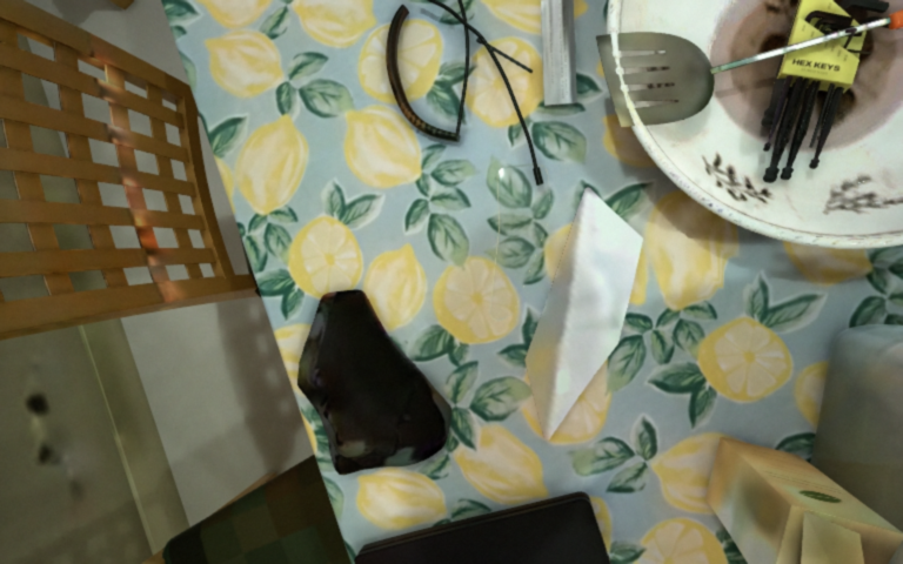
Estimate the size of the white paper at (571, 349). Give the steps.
Physical size: about 20.4 cm
Endpoints: (542, 433), (618, 216)
Apparent size = sqrt((618 - 542)^2 + (433 - 216)^2) = 230 px
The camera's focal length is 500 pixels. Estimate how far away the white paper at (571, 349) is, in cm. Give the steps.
Depth = focal length * physical size / apparent size = 500 * 20.4 / 230 = 44.3 cm
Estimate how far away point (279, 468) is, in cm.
129.5
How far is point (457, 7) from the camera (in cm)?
45.8
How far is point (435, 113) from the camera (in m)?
0.463
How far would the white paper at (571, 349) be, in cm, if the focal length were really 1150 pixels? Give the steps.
Depth = focal length * physical size / apparent size = 1150 * 20.4 / 230 = 102.0 cm
